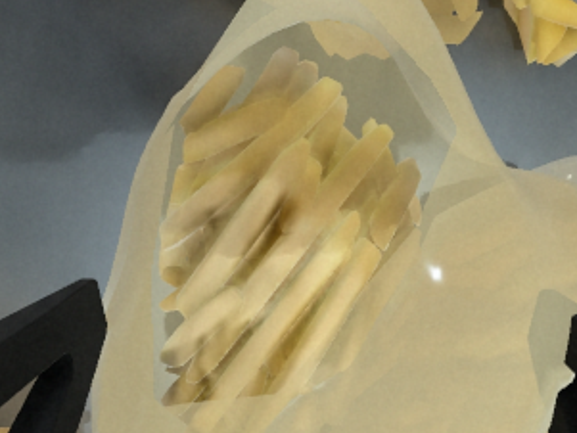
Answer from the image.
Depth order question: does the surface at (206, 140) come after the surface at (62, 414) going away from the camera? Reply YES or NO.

YES

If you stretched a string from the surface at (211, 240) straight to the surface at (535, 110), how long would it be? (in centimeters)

12

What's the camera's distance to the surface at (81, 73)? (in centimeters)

18

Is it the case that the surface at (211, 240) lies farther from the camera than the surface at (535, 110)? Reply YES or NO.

NO

